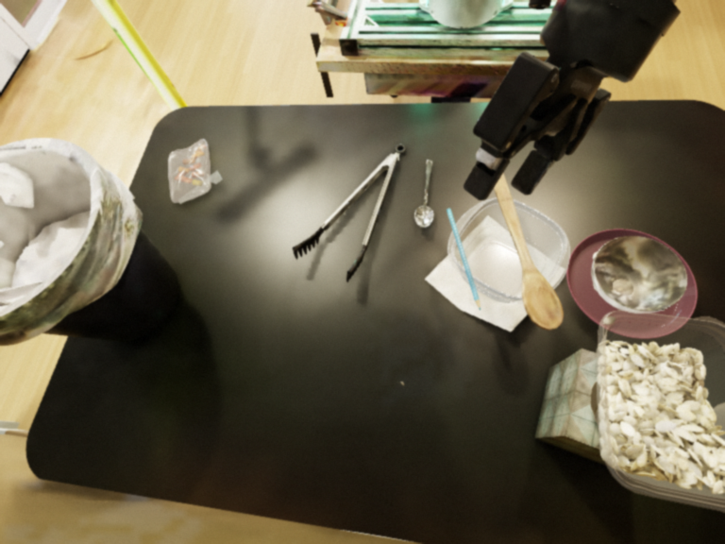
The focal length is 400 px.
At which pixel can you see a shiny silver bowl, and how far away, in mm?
(649, 280), 625 mm

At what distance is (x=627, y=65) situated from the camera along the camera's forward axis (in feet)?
0.886

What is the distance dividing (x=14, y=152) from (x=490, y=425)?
78.8cm

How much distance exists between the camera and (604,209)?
70.6cm

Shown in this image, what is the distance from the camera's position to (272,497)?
23.17 inches

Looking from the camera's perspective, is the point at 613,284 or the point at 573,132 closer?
the point at 573,132

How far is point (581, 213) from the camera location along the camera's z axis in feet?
2.322

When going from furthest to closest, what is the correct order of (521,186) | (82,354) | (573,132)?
(82,354) → (521,186) → (573,132)

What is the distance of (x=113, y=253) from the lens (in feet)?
1.732

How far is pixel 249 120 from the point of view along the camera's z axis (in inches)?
35.64

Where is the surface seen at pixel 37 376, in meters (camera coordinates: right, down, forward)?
(-1.212, 0.389, 1.488)

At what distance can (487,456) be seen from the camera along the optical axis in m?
0.574

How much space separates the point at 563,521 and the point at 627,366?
0.236 m

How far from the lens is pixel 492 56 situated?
81.6 cm

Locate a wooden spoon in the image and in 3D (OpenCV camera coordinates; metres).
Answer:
(543, 312), at (0.248, 0.055, 0.547)

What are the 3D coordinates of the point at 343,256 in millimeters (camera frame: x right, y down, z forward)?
(-36, -29, 735)

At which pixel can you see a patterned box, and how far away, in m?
(555, 426), 0.500 m

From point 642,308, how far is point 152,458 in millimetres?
794

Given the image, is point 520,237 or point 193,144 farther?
point 193,144

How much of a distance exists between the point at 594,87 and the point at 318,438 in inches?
22.02
